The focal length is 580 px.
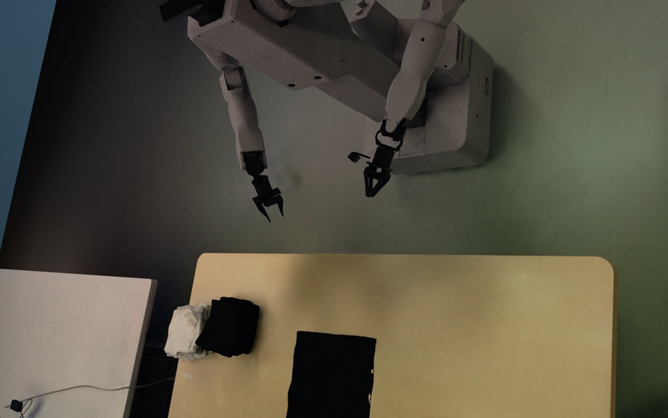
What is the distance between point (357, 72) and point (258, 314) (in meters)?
0.883

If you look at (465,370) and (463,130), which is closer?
(465,370)

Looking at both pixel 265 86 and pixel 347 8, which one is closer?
pixel 347 8

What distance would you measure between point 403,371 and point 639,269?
36.79 inches

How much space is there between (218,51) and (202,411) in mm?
1250

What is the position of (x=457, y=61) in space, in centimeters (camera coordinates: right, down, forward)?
(47.2, -56.2, 220.1)

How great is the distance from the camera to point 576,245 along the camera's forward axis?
81.51 inches

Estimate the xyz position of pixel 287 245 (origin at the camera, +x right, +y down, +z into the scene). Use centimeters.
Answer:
(-24.3, 19.1, 304.1)

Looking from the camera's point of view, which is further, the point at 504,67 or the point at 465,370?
the point at 504,67

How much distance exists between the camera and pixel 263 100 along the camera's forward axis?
3494 mm

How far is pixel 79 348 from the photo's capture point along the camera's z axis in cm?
260.1

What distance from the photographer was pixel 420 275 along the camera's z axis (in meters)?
1.592

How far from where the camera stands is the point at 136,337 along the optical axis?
91.84 inches

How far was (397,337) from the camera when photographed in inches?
62.56

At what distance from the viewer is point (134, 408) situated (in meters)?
2.730

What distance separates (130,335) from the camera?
2367mm

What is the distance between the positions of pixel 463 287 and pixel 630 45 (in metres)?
1.267
